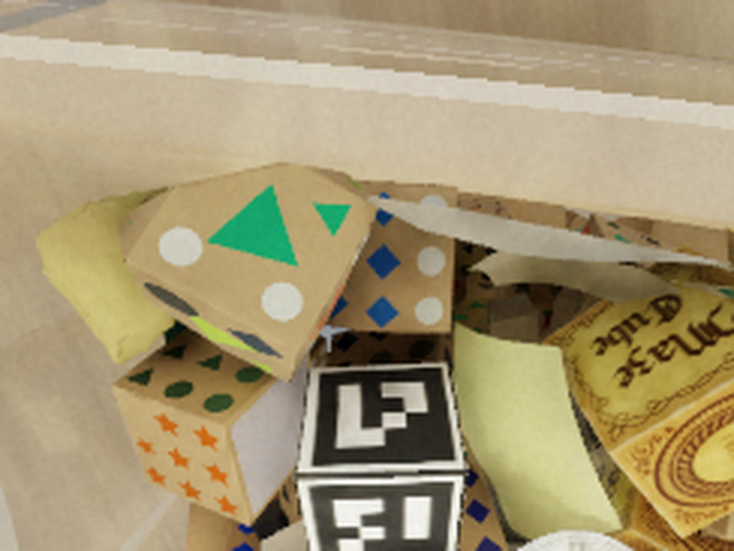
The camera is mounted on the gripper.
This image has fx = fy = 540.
Query: Is the separation between the tan patterned polyhedron at pixel [212, 260] and the camera under 33 centimeters?
Result: yes
Query: please estimate depth for the surface at [645, 504]
No need to be exact. Tell me briefly.
Result: 18 centimeters from the camera.
Query: So how far away from us is the surface at [512, 209] in this picture? No need to be exact. Tell me briefly.
Result: About 26 centimeters.
Query: What's the range from the camera to the surface at [642, 480]? No need to be exact. Tell me briefly.
Result: 15 centimeters from the camera.
Query: Tell me how far into the scene the surface at [245, 450] sits, measured from the camera. No need to be exact. Tell me briefly.
Result: 20 centimeters or so.
Query: From where this photo was taken, how far away is the surface at [347, 447]? No need to be exact. Tell me briefly.
Result: Looks like 18 centimeters.
Query: Could you tell me how far apart the surface at [642, 480] and the tan patterned polyhedron at pixel [212, 260] really are? No need to be exact. Tell me briefly.
Result: Roughly 14 centimeters.
Query: what is distance of the surface at [555, 338] to the camera
No need to be exact. Tell me briefly.
Result: 19 centimeters or so.
